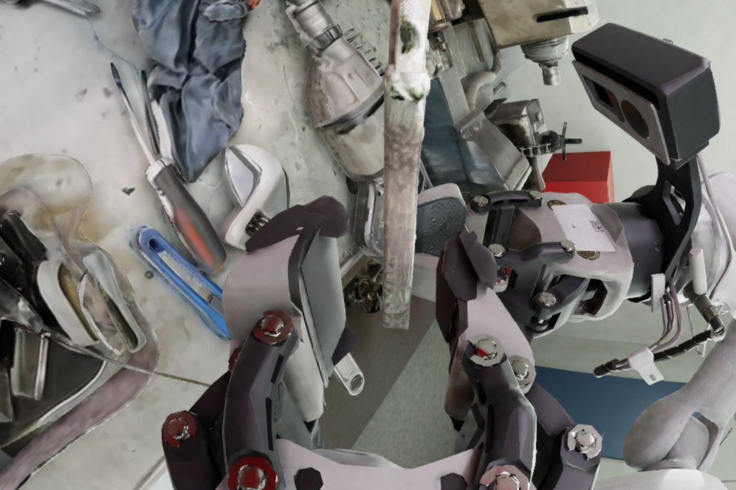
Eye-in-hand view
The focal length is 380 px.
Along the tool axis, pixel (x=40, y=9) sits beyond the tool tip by 13.8 centimeters.
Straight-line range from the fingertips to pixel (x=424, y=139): 41.2 centimeters.
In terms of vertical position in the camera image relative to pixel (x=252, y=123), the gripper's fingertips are further down.
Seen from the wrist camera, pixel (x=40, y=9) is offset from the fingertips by 28.0 centimeters to the left.
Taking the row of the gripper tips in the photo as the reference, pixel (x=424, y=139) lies above it.
